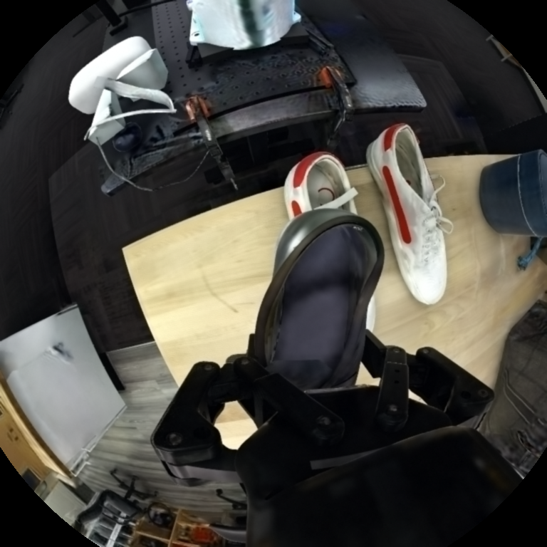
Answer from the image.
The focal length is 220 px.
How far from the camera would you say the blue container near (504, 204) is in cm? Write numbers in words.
Twenty-one centimetres.

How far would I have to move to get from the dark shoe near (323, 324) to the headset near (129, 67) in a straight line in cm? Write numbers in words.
Forty centimetres.

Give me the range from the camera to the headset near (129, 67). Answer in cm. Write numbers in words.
Sixteen centimetres.

